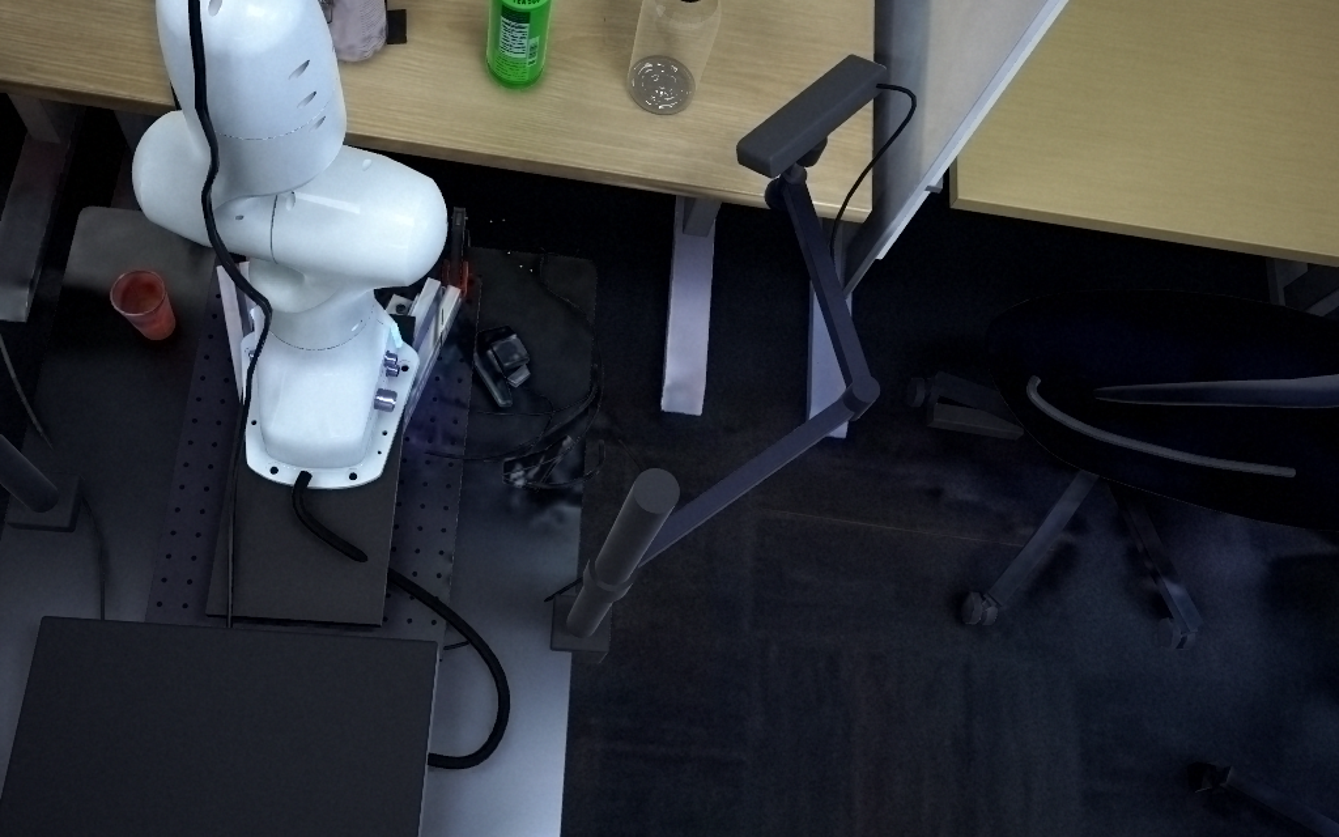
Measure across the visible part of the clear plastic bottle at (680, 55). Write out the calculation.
Real size ≈ 8.6 cm
Endpoints: (633, 47), (707, 61)
Size in pixels = √((707 − 633)² + (61 − 47)²) = 75 px
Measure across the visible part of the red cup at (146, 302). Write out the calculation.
Real size ≈ 5.4 cm
Endpoints: (129, 321), (164, 284)
Size in pixels = √((164 − 129)² + (321 − 284)²) = 51 px
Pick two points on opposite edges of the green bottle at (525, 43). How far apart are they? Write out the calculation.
Real size ≈ 6.6 cm
Endpoints: (487, 42), (546, 45)
Size in pixels = √((546 − 487)² + (45 − 42)²) = 59 px
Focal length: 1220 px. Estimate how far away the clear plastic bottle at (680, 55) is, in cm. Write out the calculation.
Distance from the camera = focal length × real size ÷ size in pixels = 1220 × 8.6 ÷ 75 = 139.9 cm
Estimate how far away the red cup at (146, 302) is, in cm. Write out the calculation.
Distance from the camera = focal length × real size ÷ size in pixels = 1220 × 5.4 ÷ 51 = 129.2 cm
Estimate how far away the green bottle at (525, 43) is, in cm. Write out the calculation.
Distance from the camera = focal length × real size ÷ size in pixels = 1220 × 6.6 ÷ 59 = 136.5 cm
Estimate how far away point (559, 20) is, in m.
1.49
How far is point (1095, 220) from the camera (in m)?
1.53
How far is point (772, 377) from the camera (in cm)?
228.9
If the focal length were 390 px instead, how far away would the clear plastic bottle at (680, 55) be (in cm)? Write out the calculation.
Distance from the camera = focal length × real size ÷ size in pixels = 390 × 8.6 ÷ 75 = 44.7 cm
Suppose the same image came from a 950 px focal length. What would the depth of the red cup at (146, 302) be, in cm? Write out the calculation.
Distance from the camera = focal length × real size ÷ size in pixels = 950 × 5.4 ÷ 51 = 100.6 cm
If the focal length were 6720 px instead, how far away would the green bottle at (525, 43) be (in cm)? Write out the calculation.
Distance from the camera = focal length × real size ÷ size in pixels = 6720 × 6.6 ÷ 59 = 751.7 cm
